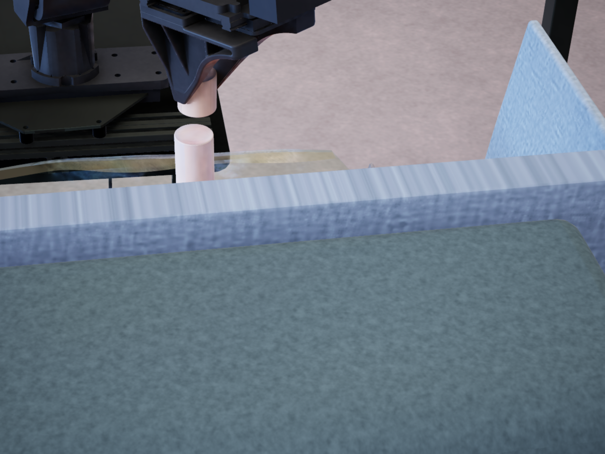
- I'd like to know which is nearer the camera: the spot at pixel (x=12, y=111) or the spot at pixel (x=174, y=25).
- The spot at pixel (x=174, y=25).
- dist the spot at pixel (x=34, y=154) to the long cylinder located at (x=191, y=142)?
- 31.5 centimeters.
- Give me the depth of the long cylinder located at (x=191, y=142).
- 100.9 centimeters.
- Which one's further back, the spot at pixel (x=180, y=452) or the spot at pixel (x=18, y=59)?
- The spot at pixel (x=18, y=59).
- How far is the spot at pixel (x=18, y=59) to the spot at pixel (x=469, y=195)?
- 74.4 centimeters.
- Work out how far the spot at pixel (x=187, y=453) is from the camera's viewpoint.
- 56.1 centimeters.
